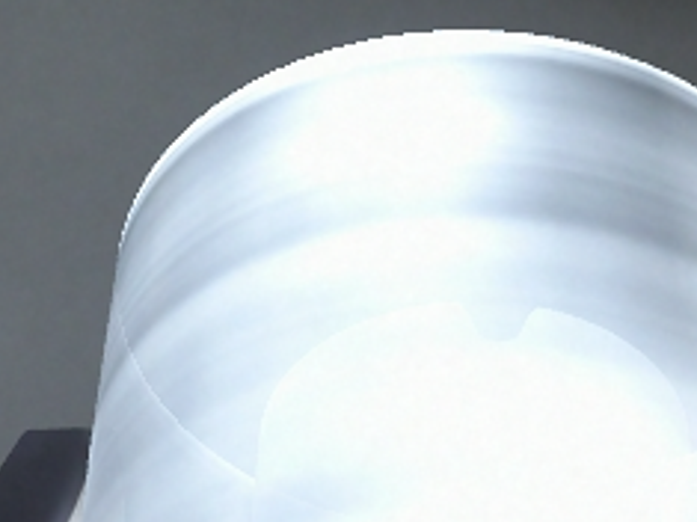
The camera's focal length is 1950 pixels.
Determine whether pixel (40,212) is located at a distance greater than 16 cm from the camera. Return a boolean.

True

What's the depth to pixel (93,72)? Measure in centimetres. Digits only.

27.4

Pixel (692,22) is how far from pixel (40,212)? Measure in centimetres. Digits only.

9.4

Quick one: depth of pixel (22,312)? Measure in centimetres. Digits only.

25.3

Looking at this photo, is pixel (63,464) or pixel (117,209) farther from where the picture was taken?

pixel (117,209)

Judging from the image, how far is pixel (117,209) from pixel (93,72)? Measure in centimetres. Digits only.

2.4

